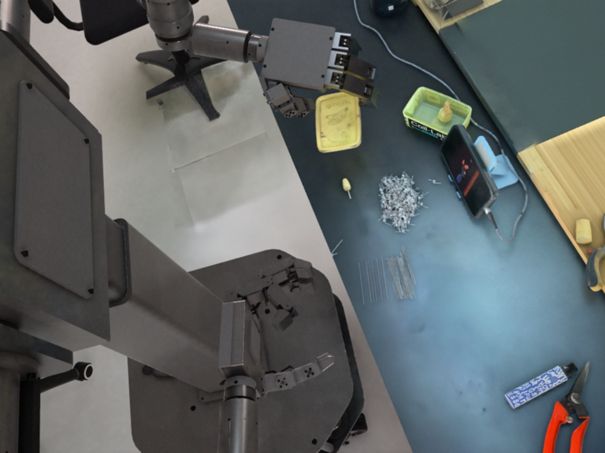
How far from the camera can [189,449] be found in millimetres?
1367

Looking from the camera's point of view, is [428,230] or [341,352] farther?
[341,352]

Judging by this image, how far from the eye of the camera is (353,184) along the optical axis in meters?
1.076

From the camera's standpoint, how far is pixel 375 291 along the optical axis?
3.230 feet

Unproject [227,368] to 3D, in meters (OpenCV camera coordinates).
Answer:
(-0.096, 0.181, 0.756)

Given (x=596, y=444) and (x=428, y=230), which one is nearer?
(x=596, y=444)

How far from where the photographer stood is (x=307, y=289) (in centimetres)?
90.8

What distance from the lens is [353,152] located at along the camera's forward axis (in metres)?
1.104

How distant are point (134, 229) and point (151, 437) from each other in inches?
27.86

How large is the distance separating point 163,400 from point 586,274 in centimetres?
99.6

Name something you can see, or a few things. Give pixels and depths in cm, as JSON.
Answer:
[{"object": "blue phone stand", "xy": [495, 170], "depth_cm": 99.2}, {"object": "blue patterned vape pen", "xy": [539, 383], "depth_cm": 86.0}, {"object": "yellow tray", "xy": [329, 116], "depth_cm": 103.4}, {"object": "red handled shears", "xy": [573, 396], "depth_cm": 84.2}, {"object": "black phone", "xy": [458, 163], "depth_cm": 99.9}]

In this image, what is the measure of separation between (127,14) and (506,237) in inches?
55.38

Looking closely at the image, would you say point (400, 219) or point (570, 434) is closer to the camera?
point (570, 434)

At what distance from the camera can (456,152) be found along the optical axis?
1000 millimetres

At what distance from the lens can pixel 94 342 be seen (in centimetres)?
70.2

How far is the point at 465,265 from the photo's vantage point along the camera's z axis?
968mm

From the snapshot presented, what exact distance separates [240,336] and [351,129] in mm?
424

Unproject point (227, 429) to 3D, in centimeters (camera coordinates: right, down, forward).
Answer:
(-9.2, 24.7, 71.8)
